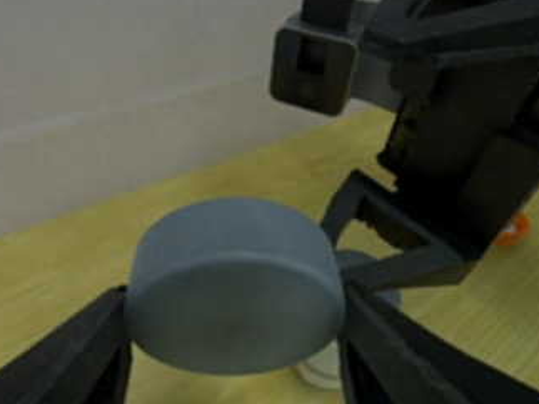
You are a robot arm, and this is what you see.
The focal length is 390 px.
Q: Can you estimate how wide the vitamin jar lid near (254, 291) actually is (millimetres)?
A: Around 44mm, I'd say.
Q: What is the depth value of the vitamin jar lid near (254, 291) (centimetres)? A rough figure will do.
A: It's roughly 8cm from the lens.
